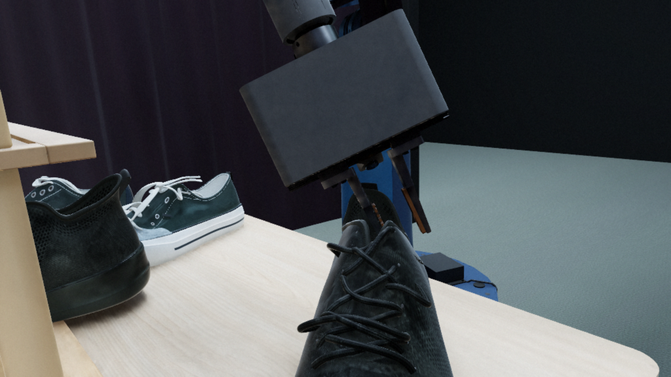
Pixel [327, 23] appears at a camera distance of 37 centimeters.
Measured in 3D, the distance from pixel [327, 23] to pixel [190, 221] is 36 centimeters.
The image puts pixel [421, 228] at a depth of 35 centimeters.
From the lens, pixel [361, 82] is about 33 centimeters away.
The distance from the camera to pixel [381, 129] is 34 centimeters.
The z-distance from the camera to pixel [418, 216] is 35 centimeters.
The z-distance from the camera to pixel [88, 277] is 42 centimeters.
